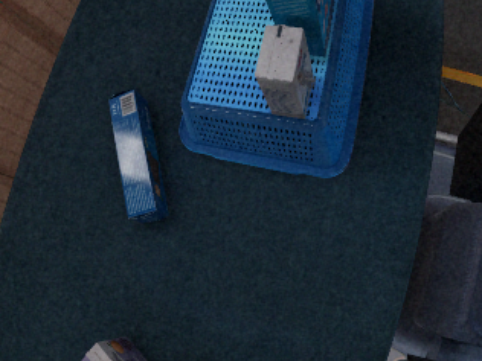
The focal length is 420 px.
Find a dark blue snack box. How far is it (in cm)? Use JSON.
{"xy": [139, 200], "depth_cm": 60.5}
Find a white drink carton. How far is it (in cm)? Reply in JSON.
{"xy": [289, 93], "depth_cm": 42.0}
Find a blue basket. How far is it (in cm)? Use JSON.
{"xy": [324, 139], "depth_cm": 50.2}
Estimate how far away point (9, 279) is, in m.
0.730
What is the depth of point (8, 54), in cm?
125.5
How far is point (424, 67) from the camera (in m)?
0.536
